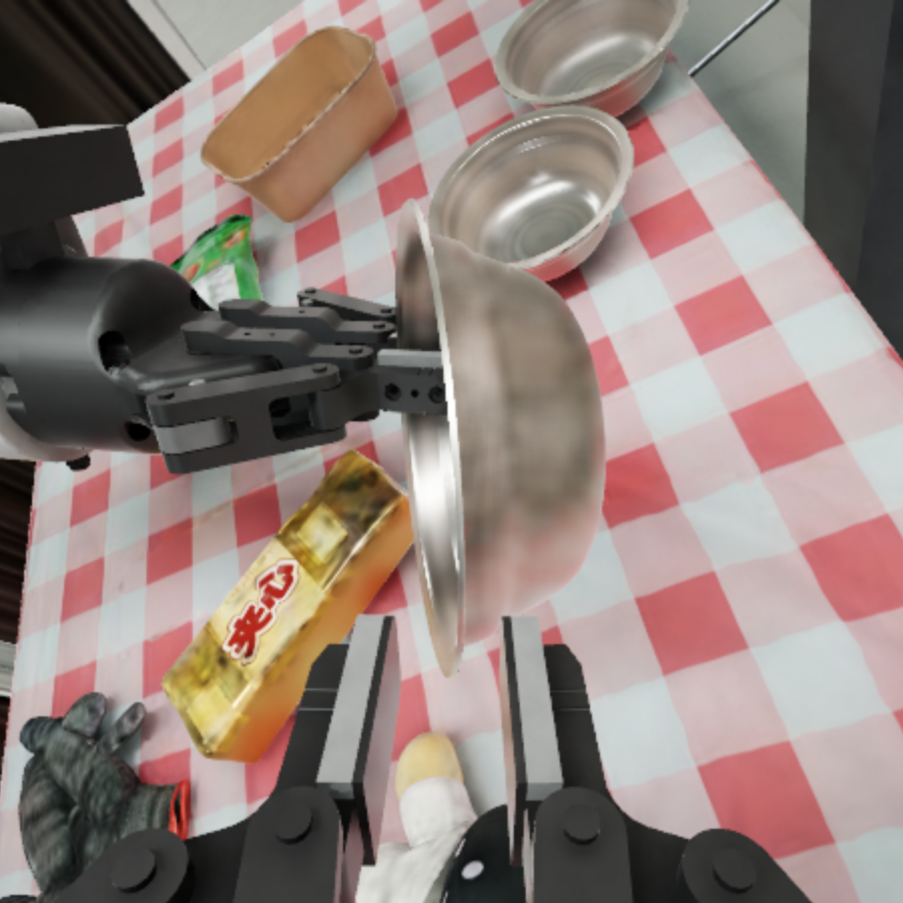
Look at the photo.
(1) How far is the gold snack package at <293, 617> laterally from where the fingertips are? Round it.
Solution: 9 centimeters to the left
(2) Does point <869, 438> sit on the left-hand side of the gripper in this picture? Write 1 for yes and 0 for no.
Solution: 0
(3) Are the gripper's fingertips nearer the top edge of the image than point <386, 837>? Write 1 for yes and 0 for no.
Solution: 1
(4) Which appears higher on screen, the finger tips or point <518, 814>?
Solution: The finger tips
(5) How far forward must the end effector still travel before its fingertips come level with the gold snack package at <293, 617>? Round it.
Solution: Approx. 18 centimeters
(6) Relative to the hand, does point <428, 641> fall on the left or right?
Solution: Left
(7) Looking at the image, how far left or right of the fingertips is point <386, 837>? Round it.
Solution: 4 centimeters to the left
